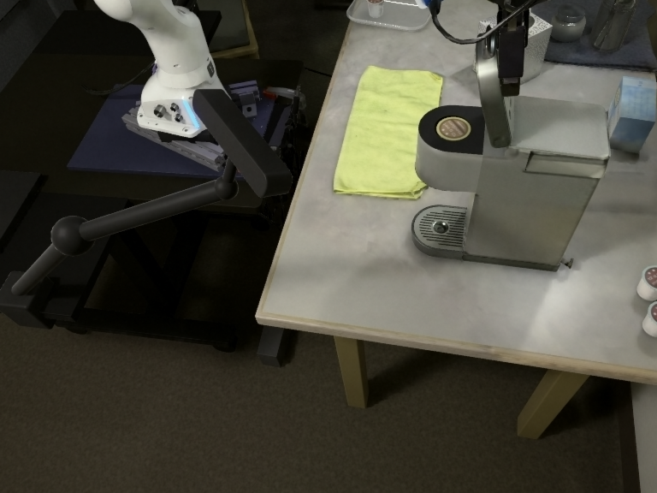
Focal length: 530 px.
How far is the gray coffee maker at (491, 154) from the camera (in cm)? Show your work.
Actual size ≈ 28.6 cm
Edge pixels: (429, 111), (581, 217)
Size in pixels = √((581 − 429)² + (217 − 111)²) = 185 px
Depth = focal length × actual size / size in pixels = 530 × 28.6 / 185 = 81.9 cm
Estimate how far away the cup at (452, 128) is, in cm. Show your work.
Actual size ≈ 5.1 cm
Edge pixels: (436, 128), (471, 128)
Size in pixels = 471 − 436 = 35 px
Depth = focal length × actual size / size in pixels = 530 × 5.1 / 35 = 77.2 cm
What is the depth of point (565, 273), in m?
0.946
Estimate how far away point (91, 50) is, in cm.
154.3
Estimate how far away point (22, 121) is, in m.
1.384
